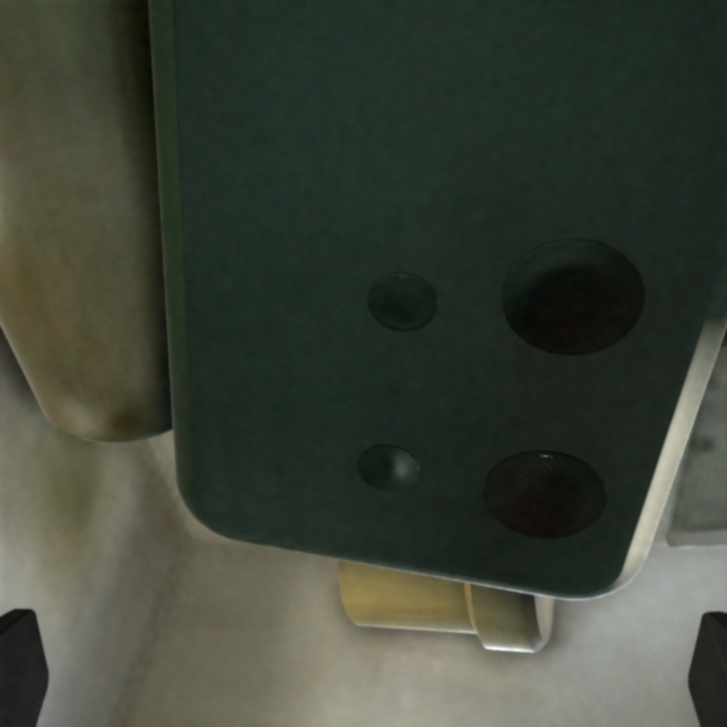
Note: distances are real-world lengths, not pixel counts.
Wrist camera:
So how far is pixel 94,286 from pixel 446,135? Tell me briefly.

Around 6.0 cm.

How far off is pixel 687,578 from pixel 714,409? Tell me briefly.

Somewhere around 5.1 cm.

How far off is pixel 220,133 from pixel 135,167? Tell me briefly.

About 1.9 cm apart.

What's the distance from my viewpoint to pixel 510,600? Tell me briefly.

14.6 cm.

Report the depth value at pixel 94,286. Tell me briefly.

Approximately 11.6 cm.

